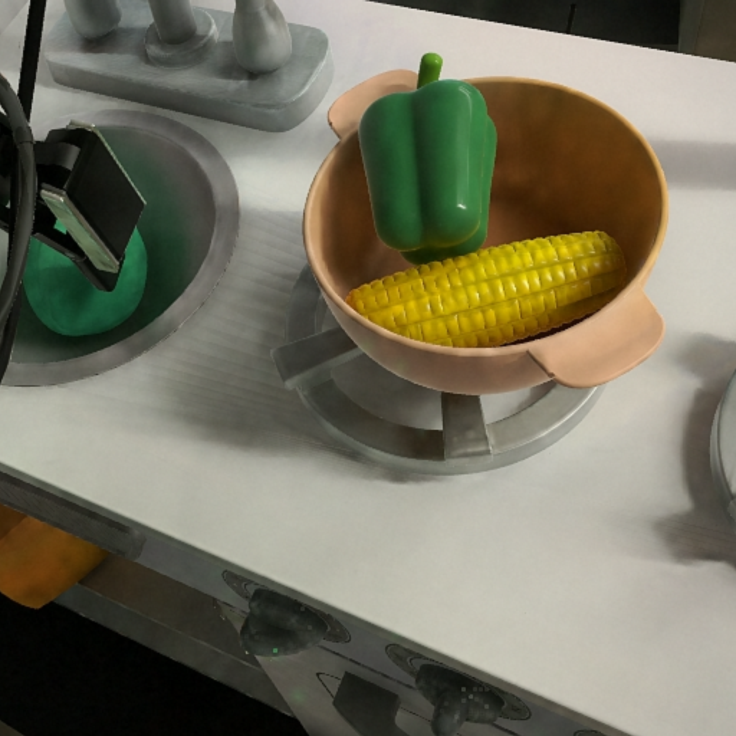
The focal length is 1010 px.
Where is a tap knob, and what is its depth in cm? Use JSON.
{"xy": [266, 20], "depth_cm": 46.4}
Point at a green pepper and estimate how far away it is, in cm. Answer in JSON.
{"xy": [401, 135], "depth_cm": 34.2}
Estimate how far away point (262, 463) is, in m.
0.399
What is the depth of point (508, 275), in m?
0.340
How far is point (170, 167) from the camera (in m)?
0.513
